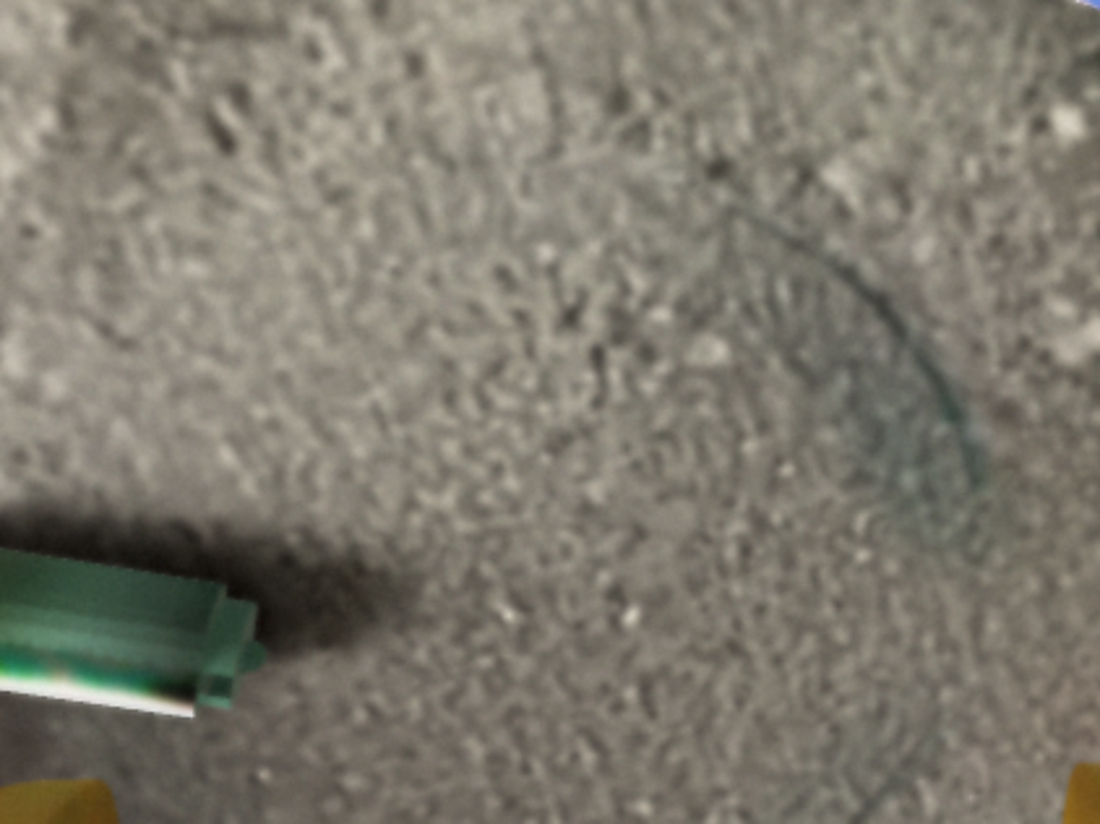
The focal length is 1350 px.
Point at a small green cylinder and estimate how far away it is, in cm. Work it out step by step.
Location: (1, 637)
Edge pixels: (37, 695), (58, 558)
Span in pixels = √((58 - 37)² + (695 - 558)²) = 139 px
Physical span ≈ 2.5 cm
Distance = focal length · physical span / span in pixels = 1350 · 2.5 / 139 = 24.3 cm
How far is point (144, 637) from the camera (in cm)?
24.2
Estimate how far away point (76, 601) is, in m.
0.242
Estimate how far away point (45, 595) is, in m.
0.241
